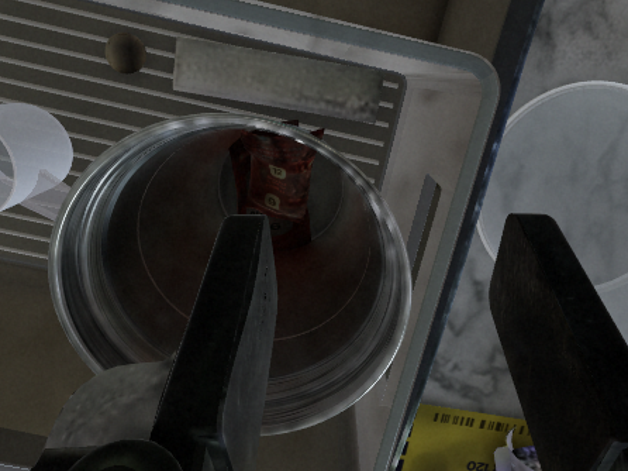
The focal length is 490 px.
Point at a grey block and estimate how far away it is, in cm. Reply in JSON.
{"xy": [197, 74], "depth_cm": 22.3}
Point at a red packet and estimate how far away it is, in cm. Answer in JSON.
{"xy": [272, 181], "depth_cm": 21.9}
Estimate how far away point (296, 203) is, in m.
0.228
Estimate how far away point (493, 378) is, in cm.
29.1
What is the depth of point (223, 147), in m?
0.229
